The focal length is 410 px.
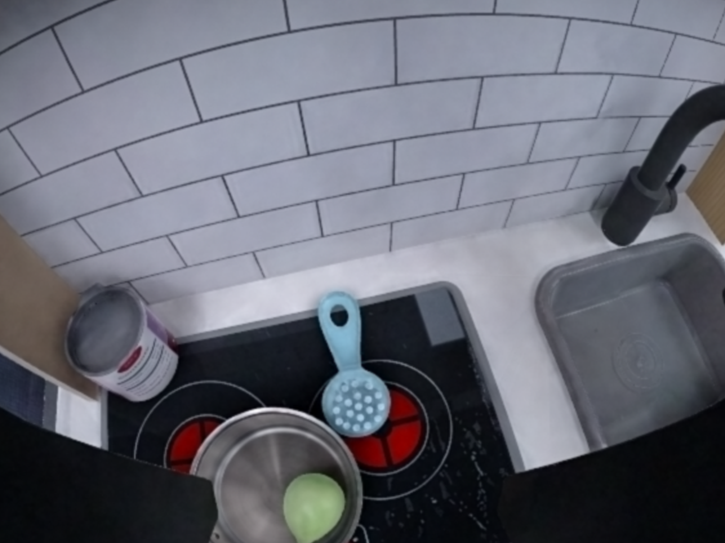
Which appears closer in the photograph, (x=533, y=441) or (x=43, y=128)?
(x=43, y=128)

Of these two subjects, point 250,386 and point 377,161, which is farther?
point 250,386

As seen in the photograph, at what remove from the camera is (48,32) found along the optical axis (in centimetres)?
11.5

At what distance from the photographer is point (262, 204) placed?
24.1 cm

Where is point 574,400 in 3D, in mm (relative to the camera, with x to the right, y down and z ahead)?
(146, 87, 245)

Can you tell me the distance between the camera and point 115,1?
4.64 inches

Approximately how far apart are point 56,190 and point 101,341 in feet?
0.326

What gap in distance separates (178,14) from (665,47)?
0.287 m

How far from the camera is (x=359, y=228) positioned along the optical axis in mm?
284

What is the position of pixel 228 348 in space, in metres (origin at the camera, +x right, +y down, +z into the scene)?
(-0.093, 0.054, 0.271)

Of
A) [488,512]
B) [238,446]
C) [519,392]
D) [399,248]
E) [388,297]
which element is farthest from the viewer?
[399,248]

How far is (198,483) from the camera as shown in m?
0.072

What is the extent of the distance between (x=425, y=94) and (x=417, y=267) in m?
0.141

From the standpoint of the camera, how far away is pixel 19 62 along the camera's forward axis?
11.8 centimetres

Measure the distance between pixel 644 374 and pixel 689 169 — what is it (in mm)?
214

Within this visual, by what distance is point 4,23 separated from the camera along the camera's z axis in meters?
0.101

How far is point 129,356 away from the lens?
21.0 centimetres

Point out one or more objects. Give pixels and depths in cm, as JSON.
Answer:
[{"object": "green fruit", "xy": [315, 507], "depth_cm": 18.6}, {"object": "light blue utensil", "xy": [367, 399], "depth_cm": 22.7}]
